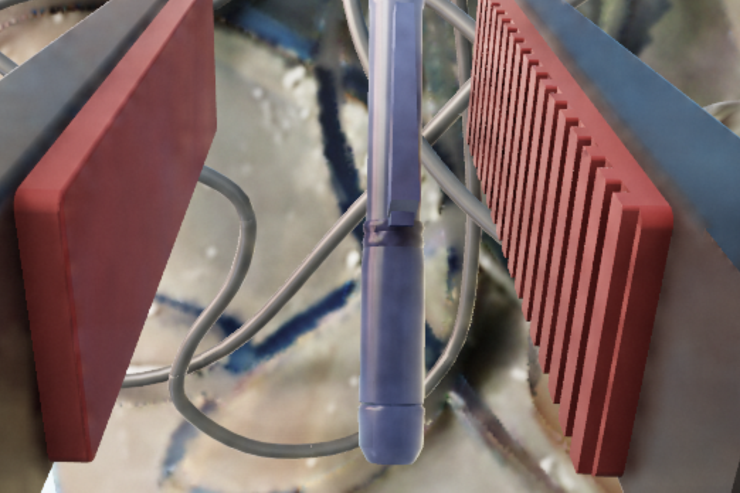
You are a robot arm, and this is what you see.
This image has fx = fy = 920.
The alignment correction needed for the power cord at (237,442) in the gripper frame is 3.5 cm left and 16.6 cm down.
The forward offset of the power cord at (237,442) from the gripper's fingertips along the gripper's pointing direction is 12.5 cm.
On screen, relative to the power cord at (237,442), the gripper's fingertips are higher.
